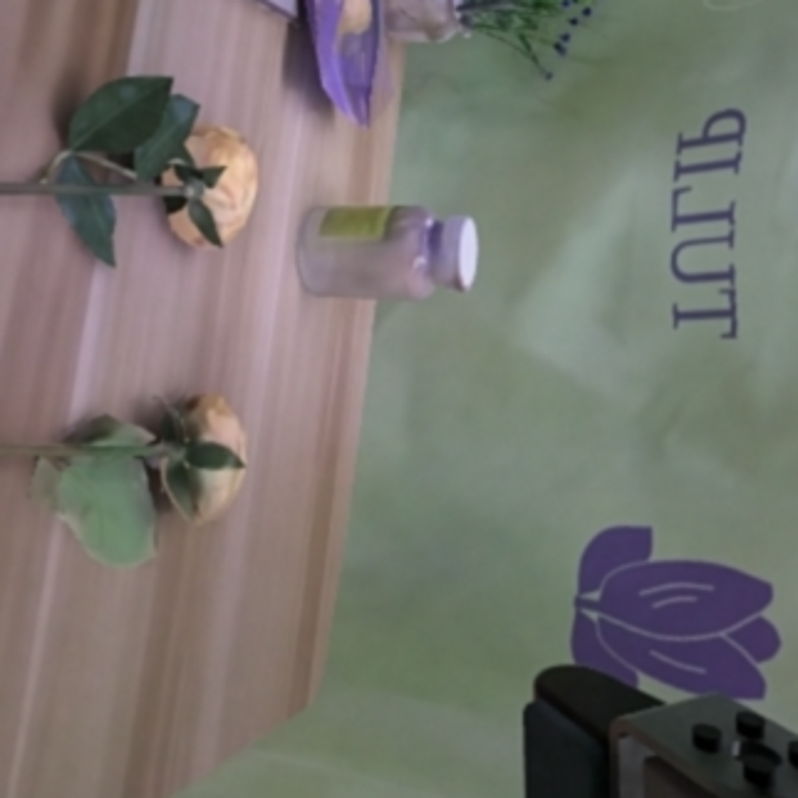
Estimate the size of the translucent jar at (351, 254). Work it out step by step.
Actual span ≈ 9.8 cm
Edge pixels: (295, 254), (438, 254)
Span in pixels = 438 - 295 = 143 px
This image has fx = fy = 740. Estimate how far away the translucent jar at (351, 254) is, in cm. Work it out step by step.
Distance from the camera = focal length · actual span / span in pixels = 740 · 9.8 / 143 = 50.7 cm
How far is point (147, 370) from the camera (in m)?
0.37
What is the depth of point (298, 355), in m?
0.53
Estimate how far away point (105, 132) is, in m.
0.31
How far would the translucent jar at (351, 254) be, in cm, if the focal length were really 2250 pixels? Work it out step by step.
Distance from the camera = focal length · actual span / span in pixels = 2250 · 9.8 / 143 = 154.2 cm
